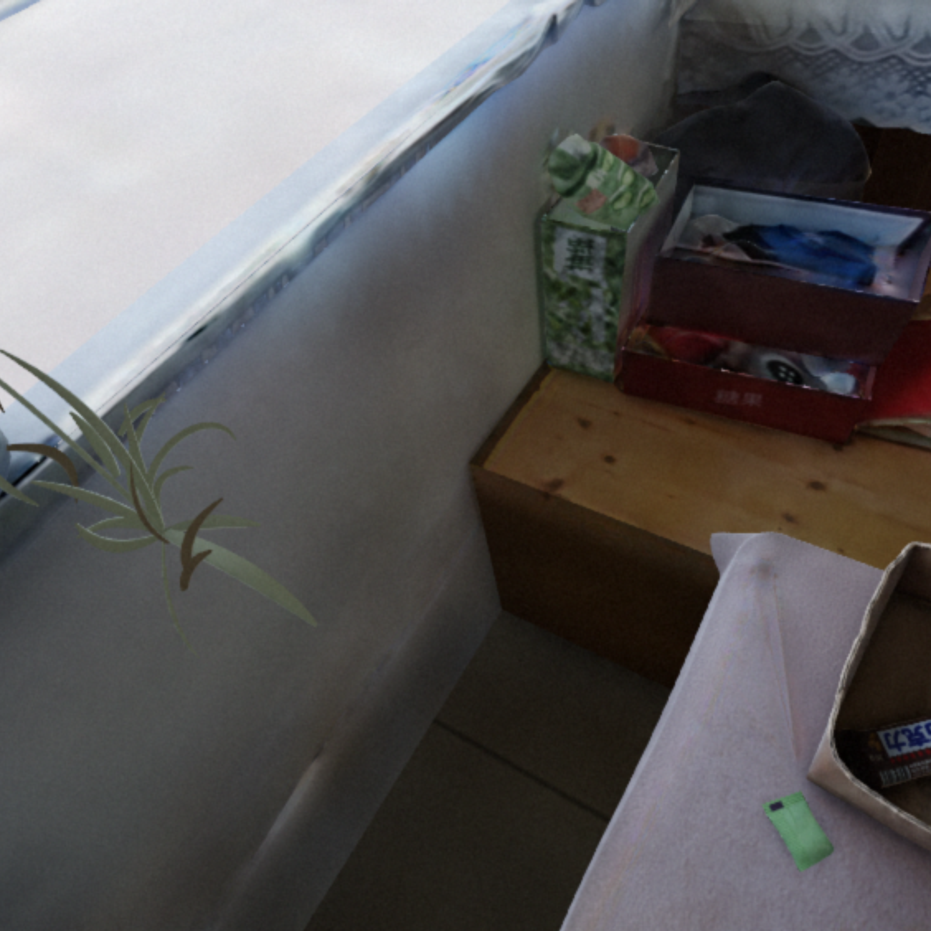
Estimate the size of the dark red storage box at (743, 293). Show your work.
Actual size ~ 29.9 cm
Opposite edges: (652, 272), (901, 331)
Size in the image = sqrt((901 - 652)**2 + (331 - 272)**2) = 256 px
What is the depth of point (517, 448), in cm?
98.8
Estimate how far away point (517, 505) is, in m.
1.005
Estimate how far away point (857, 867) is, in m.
0.420
